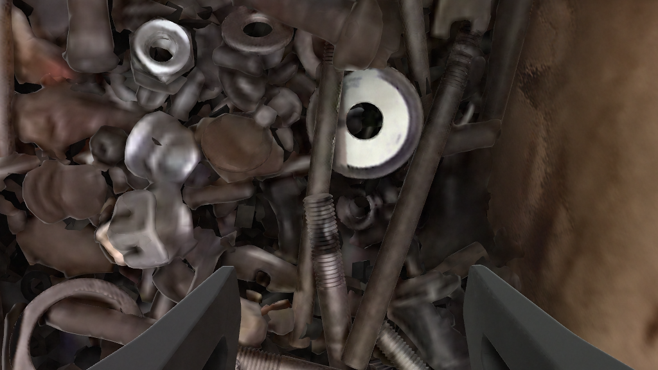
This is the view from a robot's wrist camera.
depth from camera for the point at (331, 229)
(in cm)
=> Depth: 16.3 centimeters.
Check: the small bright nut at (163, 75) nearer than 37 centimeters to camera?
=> yes
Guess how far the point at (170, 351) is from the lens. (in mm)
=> About 74 millimeters.
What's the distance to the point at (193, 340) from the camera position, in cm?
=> 8.2 centimeters.
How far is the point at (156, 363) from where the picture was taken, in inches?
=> That's 2.8 inches.
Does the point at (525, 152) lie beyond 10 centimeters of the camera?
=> yes
